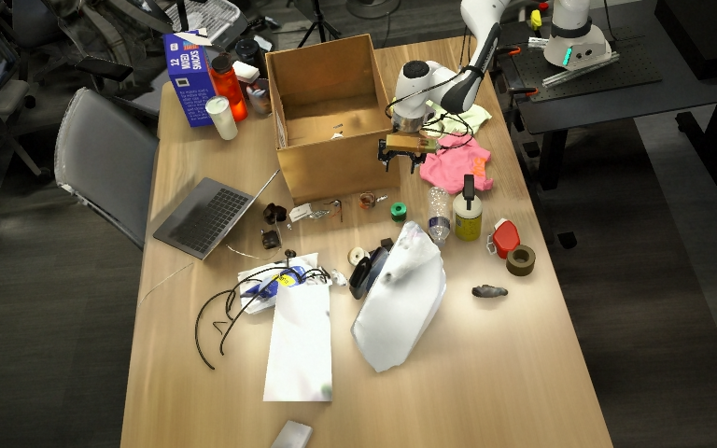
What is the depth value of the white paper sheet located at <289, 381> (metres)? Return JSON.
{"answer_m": 1.71}
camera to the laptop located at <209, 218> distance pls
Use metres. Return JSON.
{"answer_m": 2.17}
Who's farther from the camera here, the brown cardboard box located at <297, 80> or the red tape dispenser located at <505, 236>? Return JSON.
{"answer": "brown cardboard box"}
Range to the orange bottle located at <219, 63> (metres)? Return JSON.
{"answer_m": 2.27}
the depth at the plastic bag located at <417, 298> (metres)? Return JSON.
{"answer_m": 1.75}
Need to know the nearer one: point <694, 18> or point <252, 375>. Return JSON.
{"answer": "point <252, 375>"}
